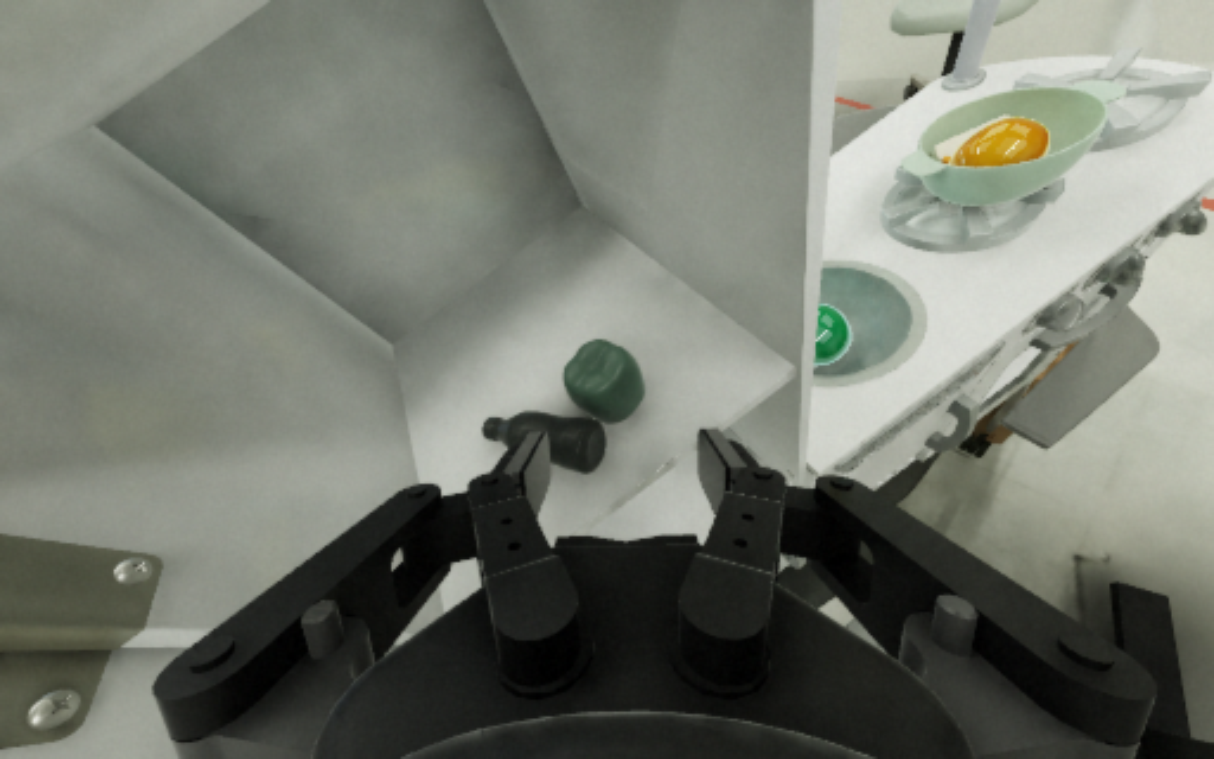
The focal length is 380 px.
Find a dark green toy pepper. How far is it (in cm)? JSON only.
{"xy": [591, 373], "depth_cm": 21.4}
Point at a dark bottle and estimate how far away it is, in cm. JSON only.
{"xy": [582, 447], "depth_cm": 20.2}
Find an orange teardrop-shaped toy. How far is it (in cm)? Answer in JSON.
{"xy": [1011, 136], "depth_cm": 31.5}
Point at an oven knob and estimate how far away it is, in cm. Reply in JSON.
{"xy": [1070, 309], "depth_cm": 35.4}
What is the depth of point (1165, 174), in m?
0.345
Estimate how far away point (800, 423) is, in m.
0.261
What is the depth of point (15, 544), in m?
0.098
